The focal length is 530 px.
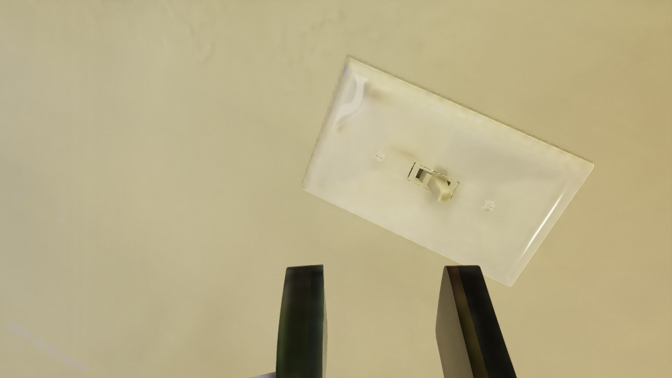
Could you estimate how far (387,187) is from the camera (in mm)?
279

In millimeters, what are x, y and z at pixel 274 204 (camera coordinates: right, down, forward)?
(-36, 9, 313)

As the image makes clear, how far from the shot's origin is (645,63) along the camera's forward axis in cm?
22.2

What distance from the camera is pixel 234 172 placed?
1.022 feet

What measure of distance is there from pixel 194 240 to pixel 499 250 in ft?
0.623

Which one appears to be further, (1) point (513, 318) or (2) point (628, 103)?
(1) point (513, 318)

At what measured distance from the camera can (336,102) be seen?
10.50 inches

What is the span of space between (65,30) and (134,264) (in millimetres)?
159

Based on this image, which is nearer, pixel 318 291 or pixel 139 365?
pixel 318 291

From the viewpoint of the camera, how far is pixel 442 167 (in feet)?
0.867

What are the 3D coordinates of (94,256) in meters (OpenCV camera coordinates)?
(-0.173, 0.048, 0.382)

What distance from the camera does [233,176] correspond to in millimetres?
313

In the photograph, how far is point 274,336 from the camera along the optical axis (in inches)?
14.21

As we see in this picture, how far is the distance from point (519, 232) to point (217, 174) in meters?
0.172

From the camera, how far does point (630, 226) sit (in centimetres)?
25.4

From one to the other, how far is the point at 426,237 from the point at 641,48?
131 mm

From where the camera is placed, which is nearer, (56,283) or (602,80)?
(602,80)
